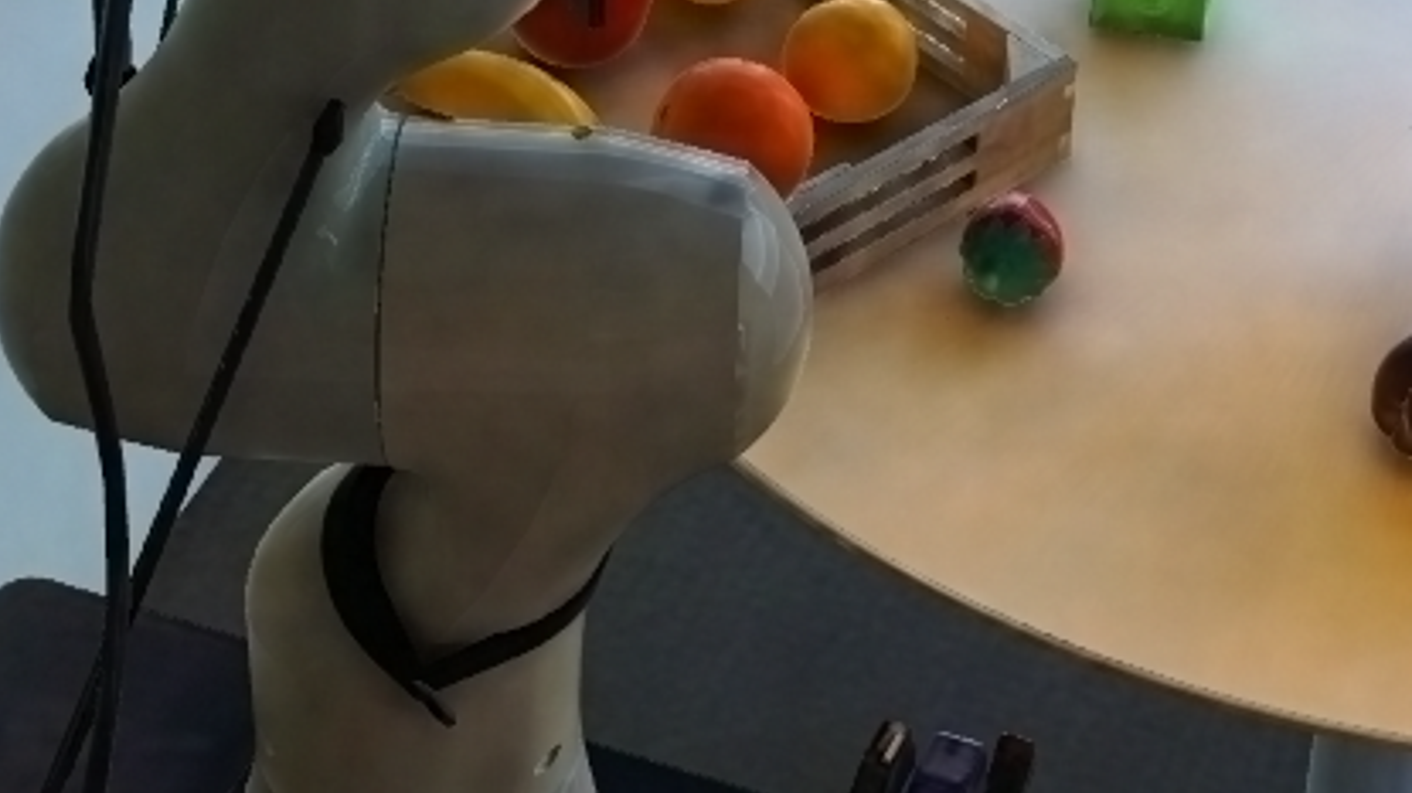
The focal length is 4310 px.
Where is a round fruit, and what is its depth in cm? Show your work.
Pixel: (838, 62)
Edge pixels: (806, 13), (897, 105)
Size in the image = √((897 - 806)² + (105 - 13)²) = 129 px
Real size ≈ 5.9 cm
Depth = focal length × real size / size in the image = 4310 × 5.9 / 129 = 197.1 cm
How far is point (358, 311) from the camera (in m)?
1.299
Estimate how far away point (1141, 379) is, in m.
1.858
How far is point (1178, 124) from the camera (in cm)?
200.9
